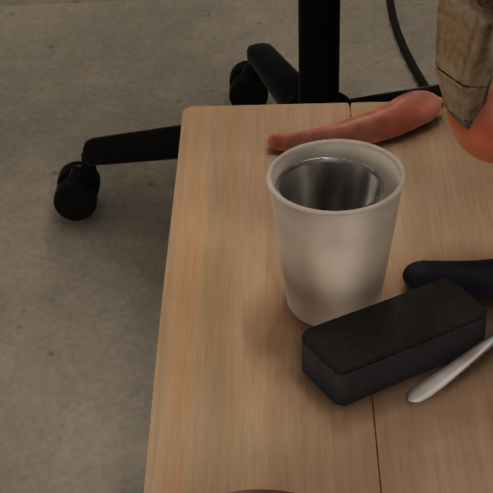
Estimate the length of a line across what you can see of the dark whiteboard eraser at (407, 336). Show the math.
True size ≈ 12.8 cm
Opposite edges: (306, 375), (484, 307)
Size in the image = sqrt((484 - 306)^2 + (375 - 307)^2) = 191 px
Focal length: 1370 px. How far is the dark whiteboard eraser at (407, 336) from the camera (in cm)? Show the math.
Depth = focal length * true size / size in the image = 1370 * 12.8 / 191 = 91.8 cm
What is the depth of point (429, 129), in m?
1.171
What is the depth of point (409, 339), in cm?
89.3
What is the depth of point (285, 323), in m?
0.966
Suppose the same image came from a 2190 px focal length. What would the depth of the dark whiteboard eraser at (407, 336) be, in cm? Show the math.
Depth = focal length * true size / size in the image = 2190 * 12.8 / 191 = 146.8 cm
